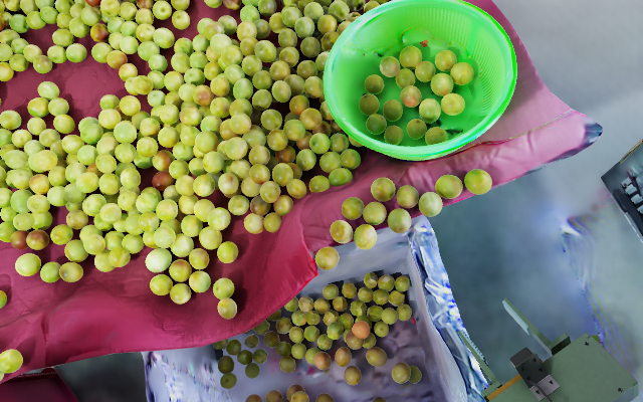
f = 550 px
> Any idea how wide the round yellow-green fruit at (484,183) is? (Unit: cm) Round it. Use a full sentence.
Edge to edge, the round yellow-green fruit at (484,183) spans 4 cm.
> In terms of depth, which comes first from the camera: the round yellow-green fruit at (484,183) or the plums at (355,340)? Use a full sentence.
Weighing the round yellow-green fruit at (484,183) against the plums at (355,340) for camera distance, the nearer is the round yellow-green fruit.
